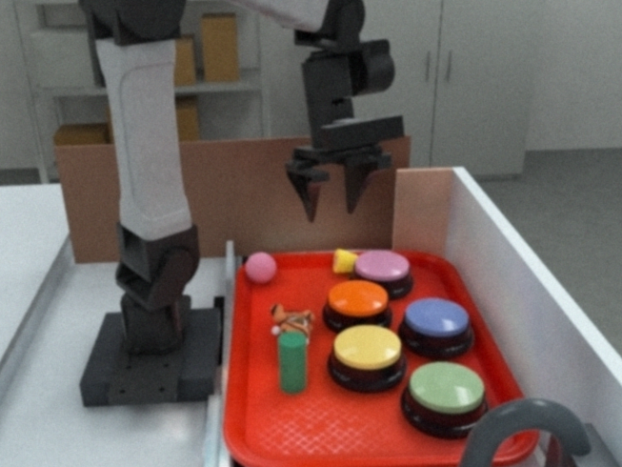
How far away from the viewer does the light green button seen at 444,412 sit? Use millimeters. Leave out the unit.
622

Find the distance between the green cylinder block seen at 294,348 and the camera. Use millimeters. Leave out the unit.
661

Based on this photo, what's the distance between the orange tiger plush toy seen at 307,316 and the blue button seen at 427,326? Use millimeters. Leave out the unit.
139

So is the orange tiger plush toy seen at 307,316 further from the camera than 380 millimeters, would you say? (Y/N)
Y

Estimate the real-world distance between the green cylinder block seen at 294,348 and the light green button seen at 444,412. Use millimeters. Leave out the unit.
155

Are the camera and the pink ball seen at 257,269 separated by more than 400 millimeters? (Y/N)
Y

How far into the scene is the blue button seen at 427,326, counting from the camera? Use millimeters. Leave out the unit.
737

what depth is the yellow button seen at 376,372 at
Use millimeters. Leave out the unit.
679

